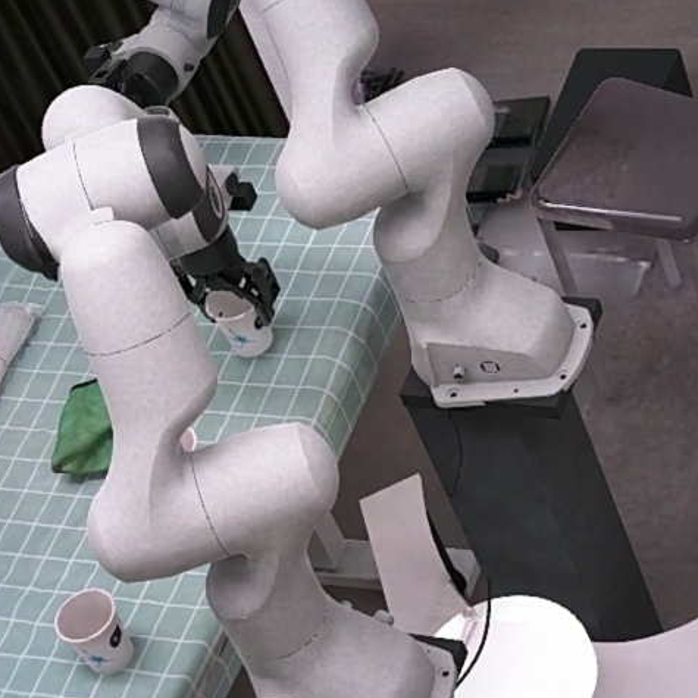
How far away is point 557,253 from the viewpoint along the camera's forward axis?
342.8 cm

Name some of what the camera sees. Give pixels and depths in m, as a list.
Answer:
- paper cup [91, 622]: 2.709 m
- stool [673, 157]: 3.324 m

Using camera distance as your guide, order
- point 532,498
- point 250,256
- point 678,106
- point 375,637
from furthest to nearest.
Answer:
point 678,106
point 250,256
point 532,498
point 375,637

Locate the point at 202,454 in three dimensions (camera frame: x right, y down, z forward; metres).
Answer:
(-0.144, 0.103, 2.313)

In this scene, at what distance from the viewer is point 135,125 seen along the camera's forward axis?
2.29 metres

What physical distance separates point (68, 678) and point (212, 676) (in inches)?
6.55

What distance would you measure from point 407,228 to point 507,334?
0.18 m

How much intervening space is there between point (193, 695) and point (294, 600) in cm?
33.2

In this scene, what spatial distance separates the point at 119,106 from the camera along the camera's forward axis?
236.6cm

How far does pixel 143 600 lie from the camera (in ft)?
9.05

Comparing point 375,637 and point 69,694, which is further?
point 69,694

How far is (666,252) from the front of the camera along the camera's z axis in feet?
12.19

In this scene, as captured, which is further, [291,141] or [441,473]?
[441,473]

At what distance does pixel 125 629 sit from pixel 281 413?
344 mm

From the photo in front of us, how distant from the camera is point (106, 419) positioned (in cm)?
291.0

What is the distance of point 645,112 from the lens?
11.180ft

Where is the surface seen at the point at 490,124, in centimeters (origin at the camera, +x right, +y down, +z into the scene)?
(15.5, -24.7, 259.8)

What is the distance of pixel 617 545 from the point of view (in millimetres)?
3134
